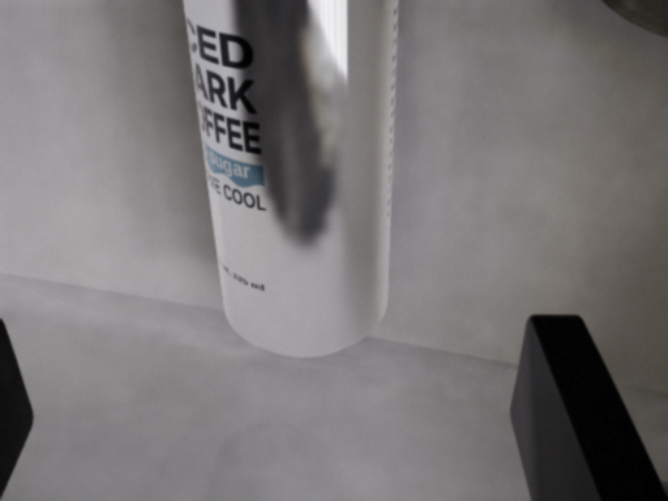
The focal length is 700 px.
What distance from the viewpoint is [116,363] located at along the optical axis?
0.27 metres

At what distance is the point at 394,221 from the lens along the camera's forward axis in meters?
0.26

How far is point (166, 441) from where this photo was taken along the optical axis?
0.24m

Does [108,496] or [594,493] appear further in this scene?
[108,496]

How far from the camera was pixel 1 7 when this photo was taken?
0.742 feet

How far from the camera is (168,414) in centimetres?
25.4

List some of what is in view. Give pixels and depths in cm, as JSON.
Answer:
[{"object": "coffee can", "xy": [268, 75], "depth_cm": 17.0}]

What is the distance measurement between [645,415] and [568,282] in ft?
0.23

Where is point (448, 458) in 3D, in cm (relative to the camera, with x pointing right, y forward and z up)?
(4.2, 25.5, -7.6)

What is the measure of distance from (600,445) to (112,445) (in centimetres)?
19.8

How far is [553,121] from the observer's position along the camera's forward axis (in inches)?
9.01

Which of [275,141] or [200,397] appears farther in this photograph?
[200,397]

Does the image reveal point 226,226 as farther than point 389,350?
No

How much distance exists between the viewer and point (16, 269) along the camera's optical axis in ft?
0.95

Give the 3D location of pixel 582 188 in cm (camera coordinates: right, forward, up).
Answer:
(8.6, 24.1, 2.1)

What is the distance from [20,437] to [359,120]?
4.47 inches

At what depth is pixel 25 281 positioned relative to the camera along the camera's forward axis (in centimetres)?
29.1

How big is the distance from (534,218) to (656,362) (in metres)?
0.09
